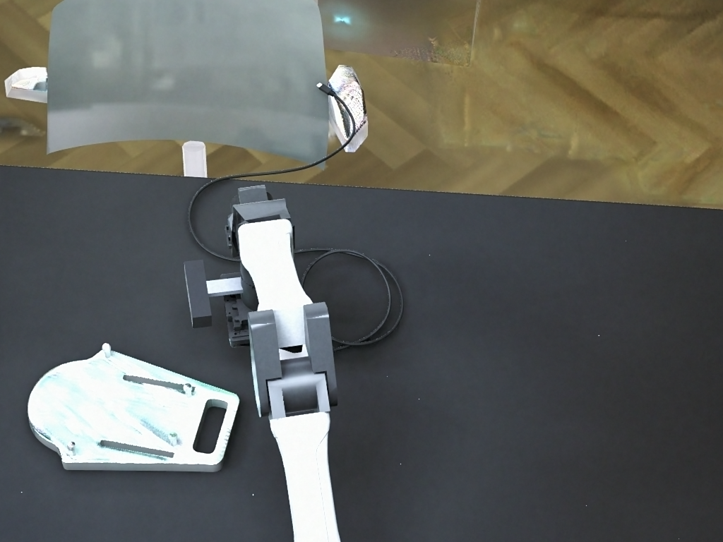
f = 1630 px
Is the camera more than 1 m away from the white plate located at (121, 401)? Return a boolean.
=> true
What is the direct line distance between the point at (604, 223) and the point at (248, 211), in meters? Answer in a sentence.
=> It's about 0.67 m.
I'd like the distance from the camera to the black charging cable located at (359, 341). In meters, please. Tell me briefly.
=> Roughly 2.29 m.
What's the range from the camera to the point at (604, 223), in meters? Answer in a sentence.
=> Its depth is about 2.45 m.
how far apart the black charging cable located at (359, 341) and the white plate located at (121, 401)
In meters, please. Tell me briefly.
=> Best guess: 0.34 m.
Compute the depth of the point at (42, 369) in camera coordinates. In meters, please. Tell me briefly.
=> About 2.26 m from the camera.
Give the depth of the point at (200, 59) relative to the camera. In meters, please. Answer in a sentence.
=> The depth is 2.73 m.
